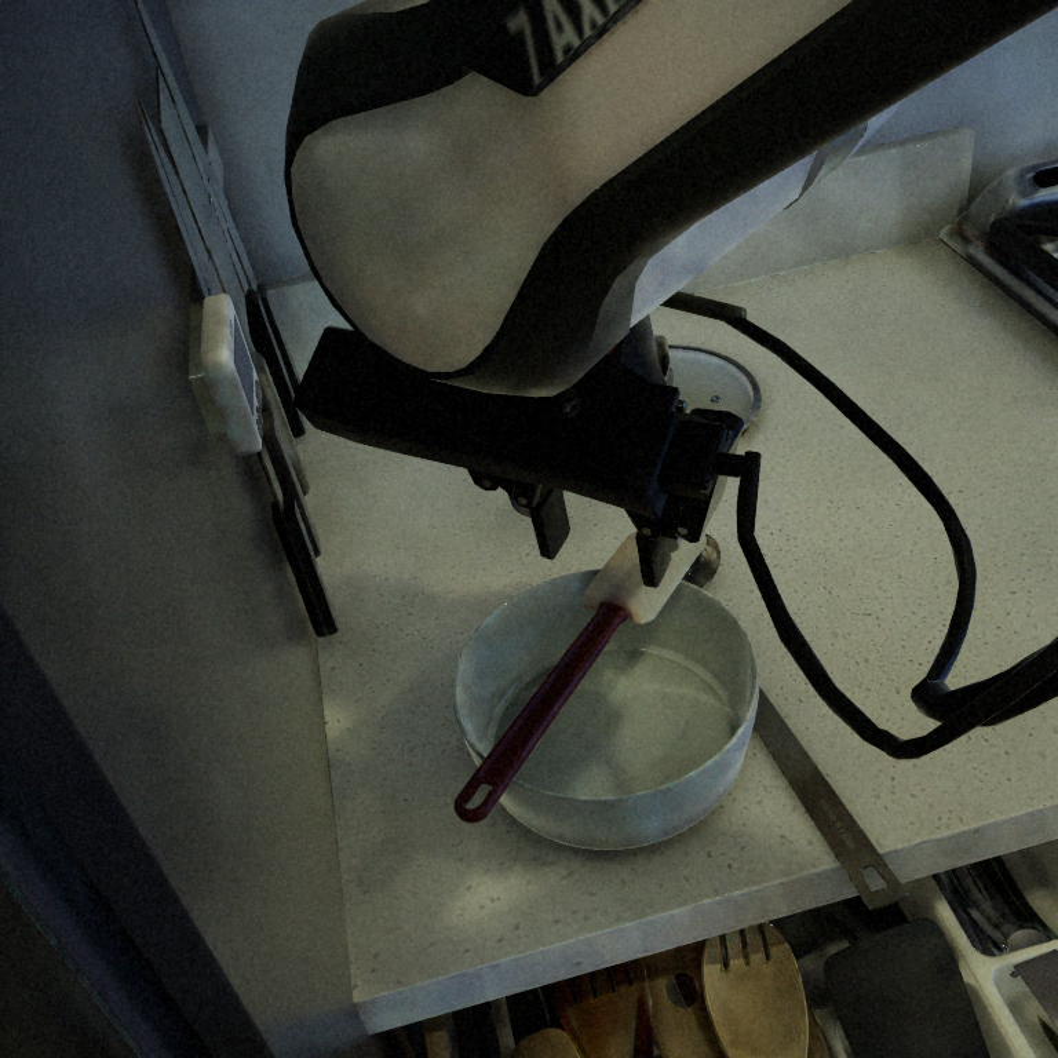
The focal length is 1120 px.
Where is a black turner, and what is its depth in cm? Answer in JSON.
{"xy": [908, 977], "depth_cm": 65.7}
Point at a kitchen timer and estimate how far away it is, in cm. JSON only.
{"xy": [237, 416], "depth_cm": 56.1}
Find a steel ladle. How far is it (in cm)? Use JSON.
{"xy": [838, 821], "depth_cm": 62.5}
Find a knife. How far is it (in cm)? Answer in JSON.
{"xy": [294, 544], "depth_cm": 71.4}
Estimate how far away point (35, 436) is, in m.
0.308
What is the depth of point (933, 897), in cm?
70.2
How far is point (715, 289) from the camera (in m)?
1.100
